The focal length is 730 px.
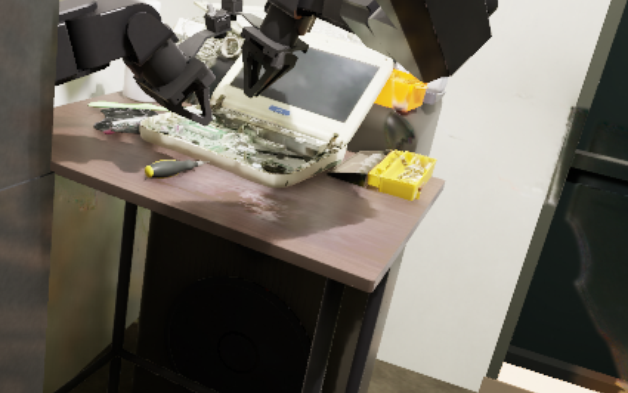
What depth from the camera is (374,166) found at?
3.577ft

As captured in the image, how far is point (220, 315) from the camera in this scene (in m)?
1.421

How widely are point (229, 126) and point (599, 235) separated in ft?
3.365

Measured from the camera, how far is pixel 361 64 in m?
1.216

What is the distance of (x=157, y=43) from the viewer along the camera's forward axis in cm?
84.0

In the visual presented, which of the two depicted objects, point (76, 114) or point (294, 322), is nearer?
point (76, 114)

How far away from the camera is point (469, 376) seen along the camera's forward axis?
6.306 ft

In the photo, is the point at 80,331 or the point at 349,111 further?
the point at 80,331

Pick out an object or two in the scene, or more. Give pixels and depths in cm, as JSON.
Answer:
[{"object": "translucent tray lid", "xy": [356, 167], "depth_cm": 113.6}, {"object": "yellow bit tray", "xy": [381, 182], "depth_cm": 104.9}]

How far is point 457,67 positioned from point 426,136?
1.856ft

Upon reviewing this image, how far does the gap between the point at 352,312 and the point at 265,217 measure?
48.1cm

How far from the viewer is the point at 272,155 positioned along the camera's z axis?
43.51 inches

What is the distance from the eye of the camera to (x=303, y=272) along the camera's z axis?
1.329 meters

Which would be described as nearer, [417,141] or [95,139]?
[95,139]

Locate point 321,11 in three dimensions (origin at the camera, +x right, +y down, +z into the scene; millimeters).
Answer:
(10, -251, 992)

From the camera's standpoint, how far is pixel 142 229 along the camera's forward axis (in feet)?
5.936

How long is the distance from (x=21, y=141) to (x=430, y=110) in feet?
3.180

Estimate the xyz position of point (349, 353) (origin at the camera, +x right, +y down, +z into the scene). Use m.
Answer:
(0.065, 0.292, 1.357)
